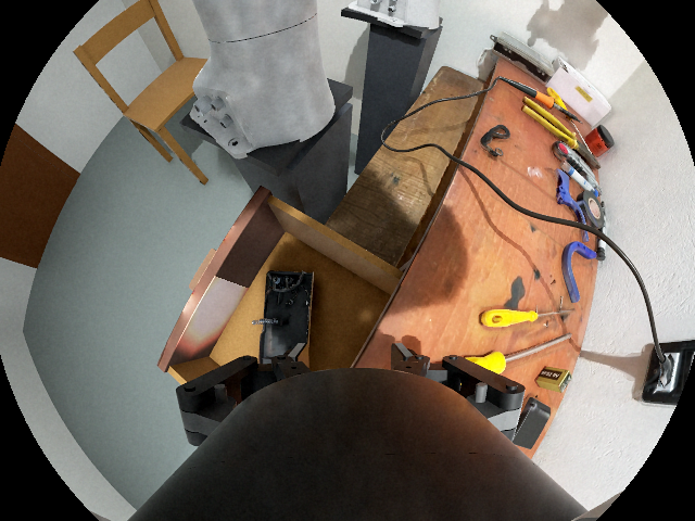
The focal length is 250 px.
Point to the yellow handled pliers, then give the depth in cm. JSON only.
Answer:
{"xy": [569, 141], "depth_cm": 30.3}

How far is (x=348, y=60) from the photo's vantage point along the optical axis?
0.727 metres

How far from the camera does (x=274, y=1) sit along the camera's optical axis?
4.20 inches

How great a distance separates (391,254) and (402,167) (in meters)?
0.177

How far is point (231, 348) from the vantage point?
1.146 ft

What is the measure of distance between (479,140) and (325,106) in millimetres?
224

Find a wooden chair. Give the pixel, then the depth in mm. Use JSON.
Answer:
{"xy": [150, 112], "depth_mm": 634}

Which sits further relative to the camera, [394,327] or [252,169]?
[252,169]

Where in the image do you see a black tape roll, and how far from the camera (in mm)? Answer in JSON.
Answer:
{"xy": [590, 199], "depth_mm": 269}

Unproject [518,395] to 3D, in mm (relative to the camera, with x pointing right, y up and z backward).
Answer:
(63, -50, -67)

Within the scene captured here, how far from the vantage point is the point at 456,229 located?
264mm

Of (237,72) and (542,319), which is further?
(542,319)

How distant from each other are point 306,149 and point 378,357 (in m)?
0.253

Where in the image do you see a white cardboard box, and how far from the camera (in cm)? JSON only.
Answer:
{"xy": [575, 98], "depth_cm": 33.1}

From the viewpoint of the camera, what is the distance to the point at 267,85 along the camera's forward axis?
187 millimetres

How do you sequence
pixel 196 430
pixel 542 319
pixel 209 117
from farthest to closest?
1. pixel 209 117
2. pixel 542 319
3. pixel 196 430

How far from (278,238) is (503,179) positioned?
13.83 inches

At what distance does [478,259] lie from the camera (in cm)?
25.7

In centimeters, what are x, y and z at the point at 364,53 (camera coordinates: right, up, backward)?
(6.0, 73.9, -66.9)

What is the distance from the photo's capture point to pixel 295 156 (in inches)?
11.04

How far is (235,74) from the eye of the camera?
0.558 ft
